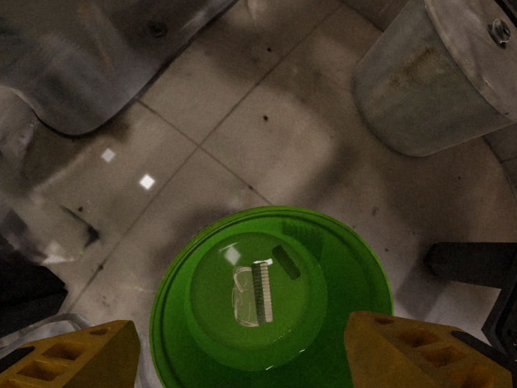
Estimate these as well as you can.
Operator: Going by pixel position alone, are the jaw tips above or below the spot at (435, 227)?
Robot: below
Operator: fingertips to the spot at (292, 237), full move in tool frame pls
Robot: right 0.070 m / down 0.082 m / forward 0.226 m
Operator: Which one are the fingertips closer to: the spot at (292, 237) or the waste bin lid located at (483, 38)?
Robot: the spot at (292, 237)
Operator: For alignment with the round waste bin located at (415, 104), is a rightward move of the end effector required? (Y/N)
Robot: Y
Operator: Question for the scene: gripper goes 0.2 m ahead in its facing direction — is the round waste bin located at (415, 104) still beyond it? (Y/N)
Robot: Y
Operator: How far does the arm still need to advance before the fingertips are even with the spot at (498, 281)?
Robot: roughly 0.130 m
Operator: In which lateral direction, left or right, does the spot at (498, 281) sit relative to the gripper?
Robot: right
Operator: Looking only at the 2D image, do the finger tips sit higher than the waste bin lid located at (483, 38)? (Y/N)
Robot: N
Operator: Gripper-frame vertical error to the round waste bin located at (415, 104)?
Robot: up 0.086 m
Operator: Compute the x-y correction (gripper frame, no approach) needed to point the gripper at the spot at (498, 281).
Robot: right 0.333 m / down 0.089 m
